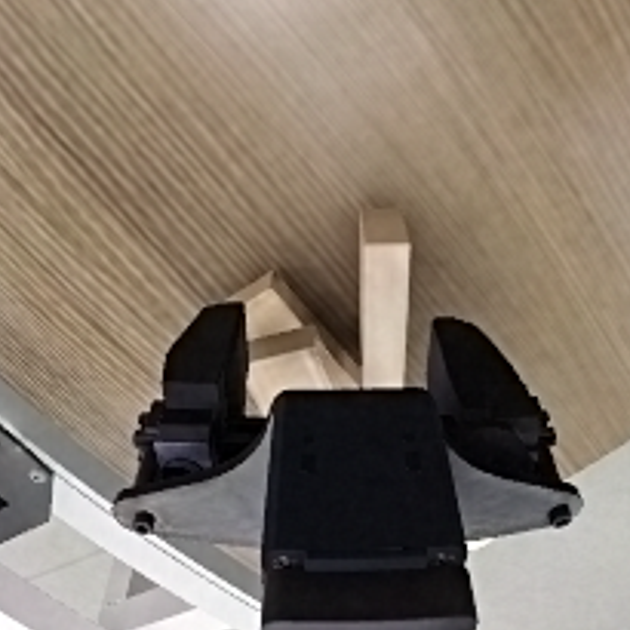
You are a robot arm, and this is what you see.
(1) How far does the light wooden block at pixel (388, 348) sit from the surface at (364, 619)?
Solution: They're about 14.7 centimeters apart.
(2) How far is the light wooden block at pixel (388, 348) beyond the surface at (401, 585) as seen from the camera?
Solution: The gap is 13.8 centimeters.
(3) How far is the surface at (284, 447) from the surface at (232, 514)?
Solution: Approximately 3.8 centimeters.
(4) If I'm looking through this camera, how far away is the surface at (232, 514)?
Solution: 12.8 centimeters, roughly.
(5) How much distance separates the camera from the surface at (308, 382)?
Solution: Maybe 22.9 centimeters.
